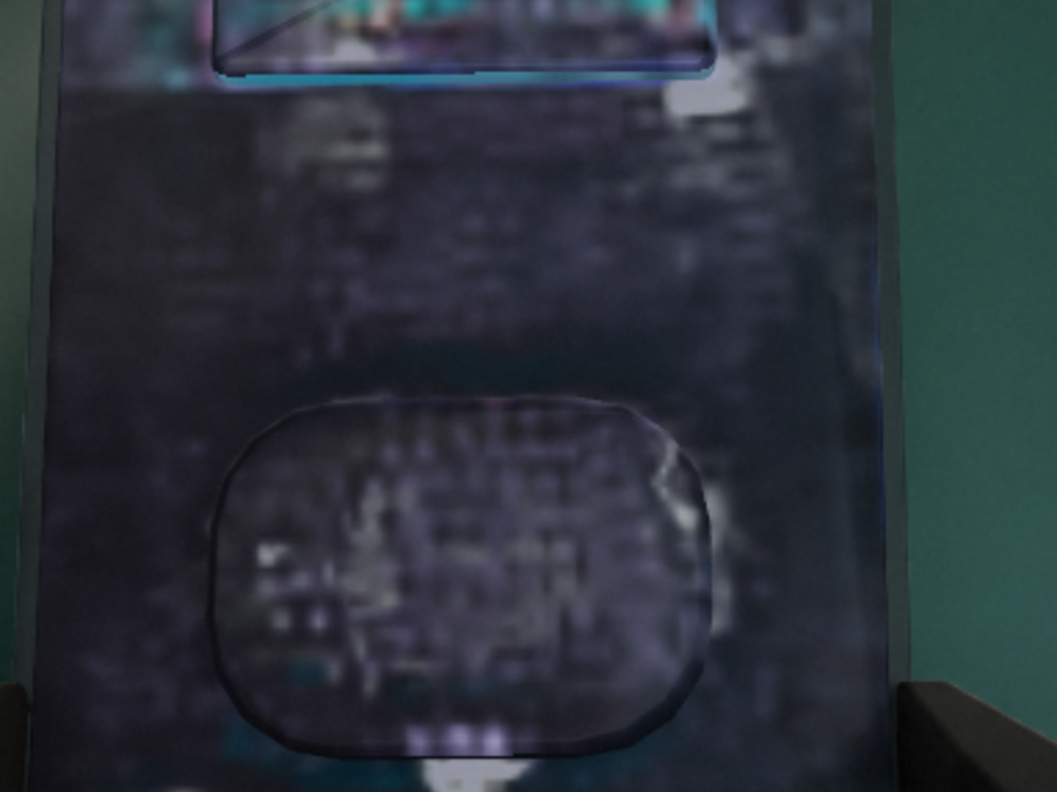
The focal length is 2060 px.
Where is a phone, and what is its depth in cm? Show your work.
Position in the image: (324, 481)
Edges: (22, 462), (905, 462)
Size in the image = 905 − 22 = 883 px
Real size ≈ 4.7 cm
Distance = focal length × real size / size in the image = 2060 × 4.7 / 883 = 11.0 cm
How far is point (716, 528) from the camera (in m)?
0.108
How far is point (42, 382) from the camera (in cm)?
11.1
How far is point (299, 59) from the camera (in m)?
0.113
